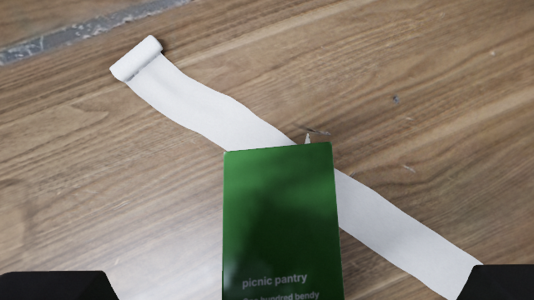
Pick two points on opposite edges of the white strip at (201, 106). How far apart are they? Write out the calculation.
True size ~ 4.8 cm
Edge pixels: (186, 128), (214, 90)
Size in pixels = sqrt((214 - 186)**2 + (128 - 90)**2) = 47 px
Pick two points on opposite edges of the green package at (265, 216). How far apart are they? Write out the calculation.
True size ~ 5.5 cm
Edge pixels: (222, 216), (337, 216)
Size in pixels = 337 - 222 = 115 px
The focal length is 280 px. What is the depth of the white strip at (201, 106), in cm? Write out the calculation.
Distance = focal length * true size / size in pixels = 280 * 4.8 / 47 = 28.6 cm
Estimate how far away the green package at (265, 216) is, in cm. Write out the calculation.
Distance = focal length * true size / size in pixels = 280 * 5.5 / 115 = 13.4 cm
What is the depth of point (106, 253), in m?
0.254
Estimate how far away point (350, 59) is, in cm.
30.3
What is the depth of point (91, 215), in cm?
26.0
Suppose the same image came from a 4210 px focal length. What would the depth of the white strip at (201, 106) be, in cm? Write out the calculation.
Distance = focal length * true size / size in pixels = 4210 * 4.8 / 47 = 430.0 cm
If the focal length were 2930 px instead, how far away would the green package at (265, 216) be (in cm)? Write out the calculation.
Distance = focal length * true size / size in pixels = 2930 * 5.5 / 115 = 140.1 cm
